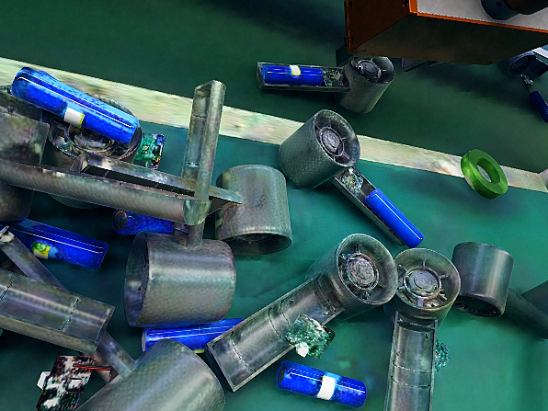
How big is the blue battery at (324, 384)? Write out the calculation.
Real size ≈ 6.5 cm
Opposite edges: (276, 372), (366, 396)
Size in the image = √((366 - 276)² + (396 - 372)²) = 93 px
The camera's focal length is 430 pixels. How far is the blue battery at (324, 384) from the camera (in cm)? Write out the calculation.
Distance = focal length × real size / size in the image = 430 × 6.5 / 93 = 30.1 cm
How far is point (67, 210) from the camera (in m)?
0.277
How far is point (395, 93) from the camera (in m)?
0.567
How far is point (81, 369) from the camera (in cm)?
22.3
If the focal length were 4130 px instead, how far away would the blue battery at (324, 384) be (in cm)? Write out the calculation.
Distance = focal length × real size / size in the image = 4130 × 6.5 / 93 = 288.7 cm
